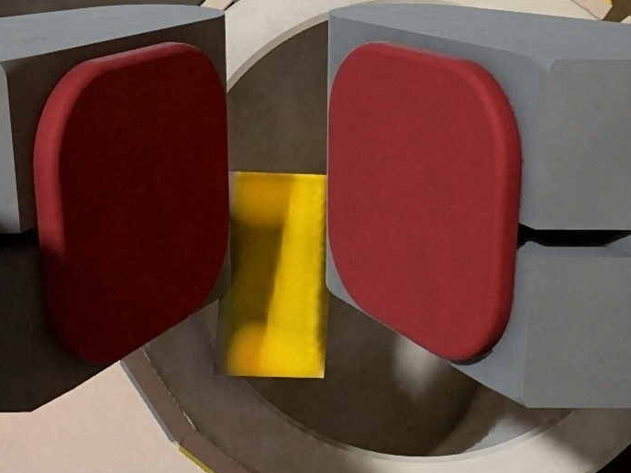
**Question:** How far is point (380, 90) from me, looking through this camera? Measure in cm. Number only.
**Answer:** 11.4

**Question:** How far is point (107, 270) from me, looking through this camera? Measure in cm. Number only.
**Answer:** 10.7

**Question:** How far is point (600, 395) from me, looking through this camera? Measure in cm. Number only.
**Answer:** 10.5

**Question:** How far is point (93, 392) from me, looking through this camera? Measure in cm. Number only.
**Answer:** 30.7

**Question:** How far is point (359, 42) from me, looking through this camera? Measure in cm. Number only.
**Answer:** 12.0

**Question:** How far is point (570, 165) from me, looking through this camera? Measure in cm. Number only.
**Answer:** 9.8

